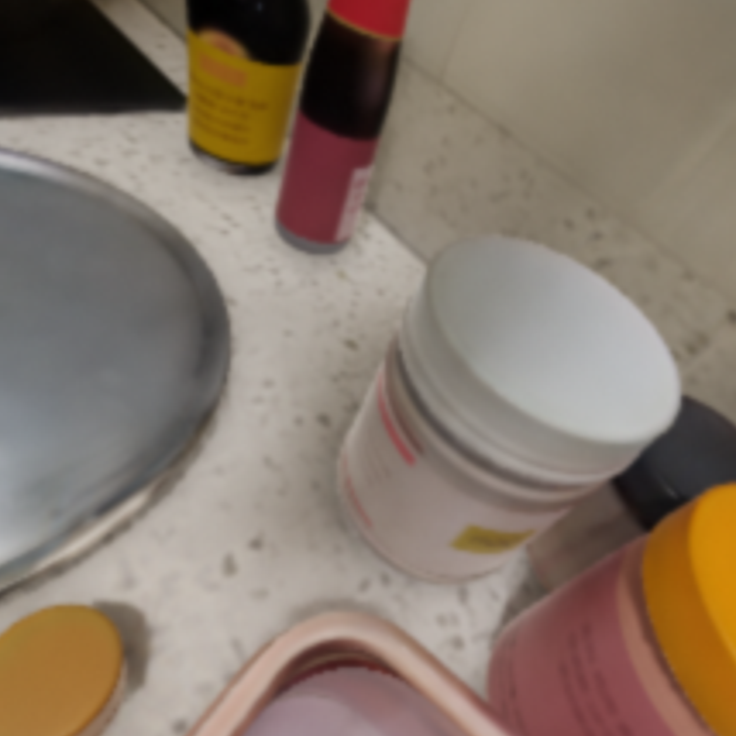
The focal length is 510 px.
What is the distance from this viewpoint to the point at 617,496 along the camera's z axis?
0.179 m

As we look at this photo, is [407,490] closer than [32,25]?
Yes

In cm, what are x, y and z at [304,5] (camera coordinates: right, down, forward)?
(-3.4, -21.9, 29.8)

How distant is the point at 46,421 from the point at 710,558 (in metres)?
0.216

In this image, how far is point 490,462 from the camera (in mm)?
151

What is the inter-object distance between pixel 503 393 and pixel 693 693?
0.251ft

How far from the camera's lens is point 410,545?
19.3cm

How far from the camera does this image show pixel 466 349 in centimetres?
13.8

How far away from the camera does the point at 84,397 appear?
0.691 feet

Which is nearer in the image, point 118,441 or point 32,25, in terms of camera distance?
point 118,441

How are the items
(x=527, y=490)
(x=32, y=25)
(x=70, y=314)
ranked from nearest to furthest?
(x=527, y=490) → (x=70, y=314) → (x=32, y=25)

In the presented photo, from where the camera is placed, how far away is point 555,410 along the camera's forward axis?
0.433ft

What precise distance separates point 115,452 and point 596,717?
181mm

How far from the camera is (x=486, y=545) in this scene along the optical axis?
0.180m

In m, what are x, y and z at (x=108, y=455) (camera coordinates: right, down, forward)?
(-0.094, 0.031, 0.202)

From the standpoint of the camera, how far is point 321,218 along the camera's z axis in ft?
1.007

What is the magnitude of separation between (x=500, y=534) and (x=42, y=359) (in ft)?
0.613

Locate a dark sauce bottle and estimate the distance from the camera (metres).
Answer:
(259, 80), 0.312 metres
